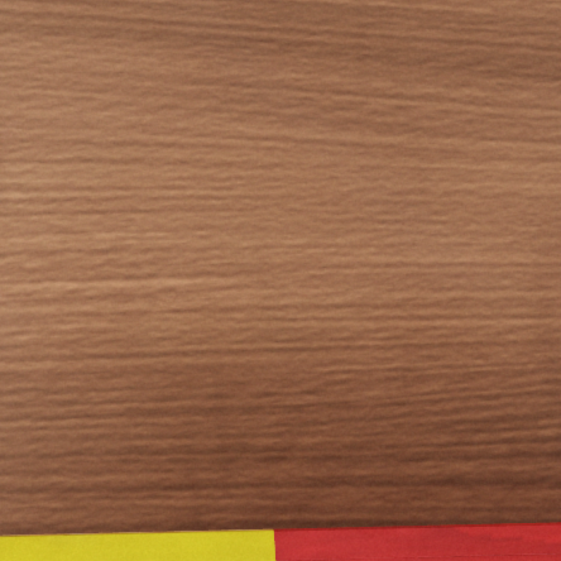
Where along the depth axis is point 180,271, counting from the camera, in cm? Around 33.1 centimetres.
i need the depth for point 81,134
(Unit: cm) Around 33.3 centimetres.
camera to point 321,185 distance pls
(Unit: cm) Around 33.8 centimetres.
